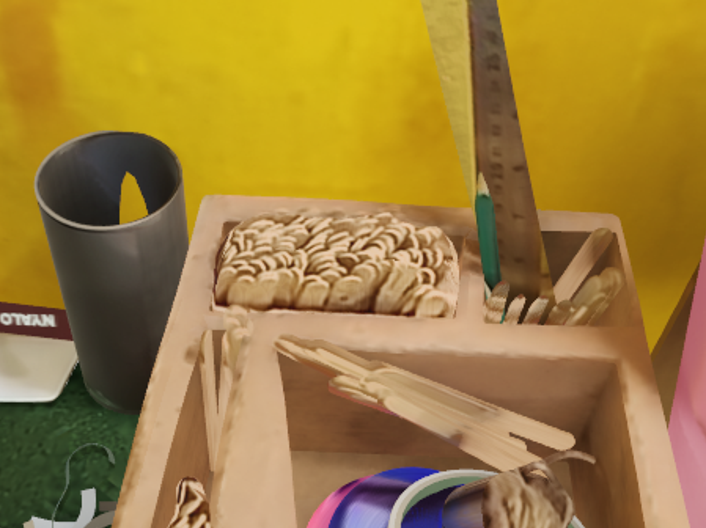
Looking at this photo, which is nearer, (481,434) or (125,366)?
(481,434)

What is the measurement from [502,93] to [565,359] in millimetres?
105

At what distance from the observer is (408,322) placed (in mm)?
369

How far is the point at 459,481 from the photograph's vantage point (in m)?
0.399

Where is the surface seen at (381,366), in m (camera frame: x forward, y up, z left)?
(0.363, -0.040, -0.011)

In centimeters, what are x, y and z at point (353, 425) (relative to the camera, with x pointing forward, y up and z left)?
(39.9, -6.9, 0.0)

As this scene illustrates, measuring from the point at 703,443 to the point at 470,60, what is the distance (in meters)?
0.170

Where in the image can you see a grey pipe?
(91, 247)

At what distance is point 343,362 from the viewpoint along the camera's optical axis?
1.182ft

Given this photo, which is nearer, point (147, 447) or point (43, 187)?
point (147, 447)

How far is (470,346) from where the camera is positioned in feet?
1.192

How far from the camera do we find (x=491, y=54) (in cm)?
33.1

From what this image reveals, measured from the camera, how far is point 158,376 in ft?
1.136

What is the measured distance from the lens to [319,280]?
0.371 meters

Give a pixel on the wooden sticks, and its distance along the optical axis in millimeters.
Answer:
(447,406), 382 millimeters

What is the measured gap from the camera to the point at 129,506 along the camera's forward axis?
0.311 meters

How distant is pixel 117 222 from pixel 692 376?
260mm

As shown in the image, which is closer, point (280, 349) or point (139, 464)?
point (139, 464)

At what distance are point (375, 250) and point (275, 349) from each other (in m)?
0.061
